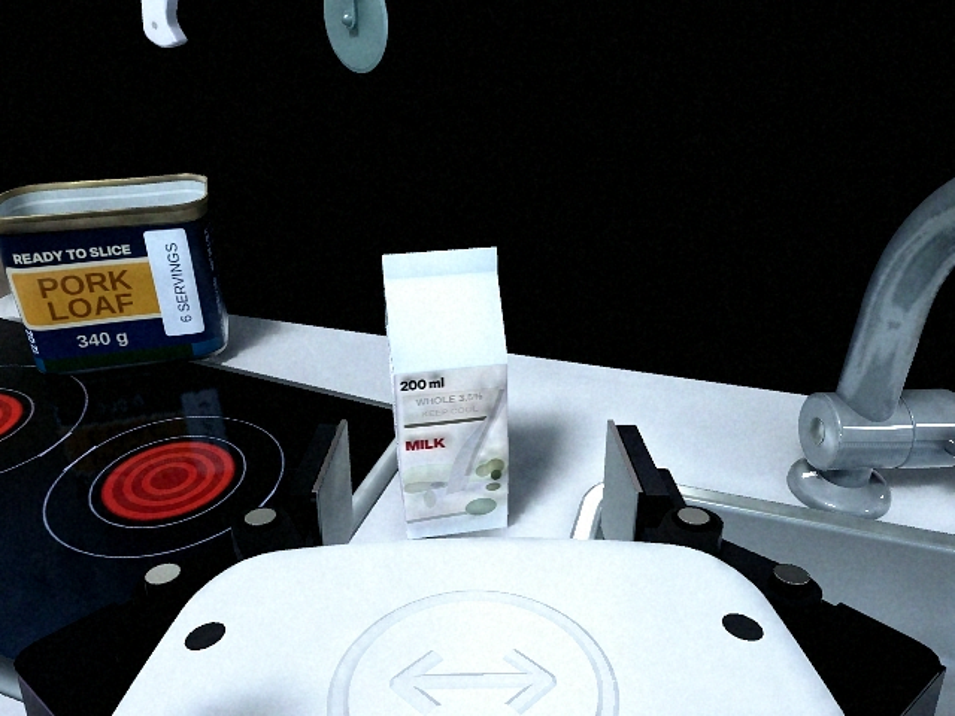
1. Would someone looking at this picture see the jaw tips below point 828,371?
yes
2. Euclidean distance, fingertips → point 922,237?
about 15.7 centimetres
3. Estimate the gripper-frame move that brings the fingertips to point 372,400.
left by 5.0 centimetres, down by 4.0 centimetres, forward by 14.0 centimetres
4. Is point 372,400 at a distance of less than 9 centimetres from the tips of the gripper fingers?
no
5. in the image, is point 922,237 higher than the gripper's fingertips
yes
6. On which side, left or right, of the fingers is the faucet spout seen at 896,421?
right
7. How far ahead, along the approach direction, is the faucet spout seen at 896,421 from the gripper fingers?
about 6.1 centimetres
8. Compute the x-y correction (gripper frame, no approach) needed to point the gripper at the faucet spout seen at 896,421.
right by 15.4 centimetres, down by 1.5 centimetres
